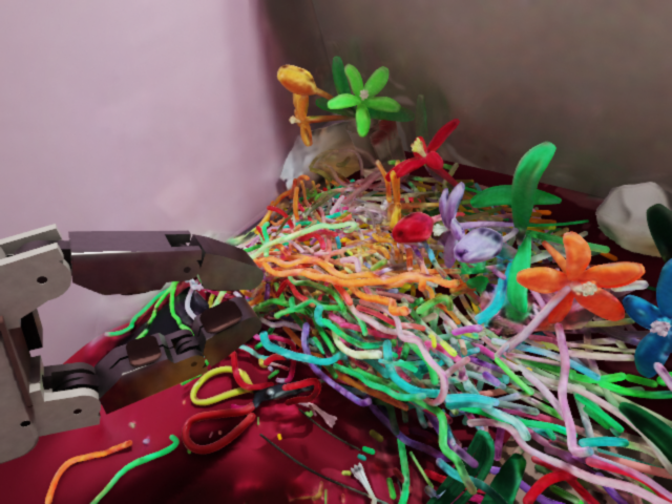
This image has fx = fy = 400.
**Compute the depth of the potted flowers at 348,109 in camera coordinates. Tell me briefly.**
Roughly 23.0 inches.

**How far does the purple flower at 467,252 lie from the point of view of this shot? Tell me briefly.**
Depth: 13.8 inches.

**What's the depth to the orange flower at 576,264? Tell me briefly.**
12.5 inches from the camera.

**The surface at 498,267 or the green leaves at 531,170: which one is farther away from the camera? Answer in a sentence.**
The surface at 498,267 sits farther back.

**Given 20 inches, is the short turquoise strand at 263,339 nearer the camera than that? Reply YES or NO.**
YES

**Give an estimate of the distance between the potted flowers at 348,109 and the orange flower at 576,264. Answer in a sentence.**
I get 15.2 inches.

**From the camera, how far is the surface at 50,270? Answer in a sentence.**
I'd say 9.0 inches.

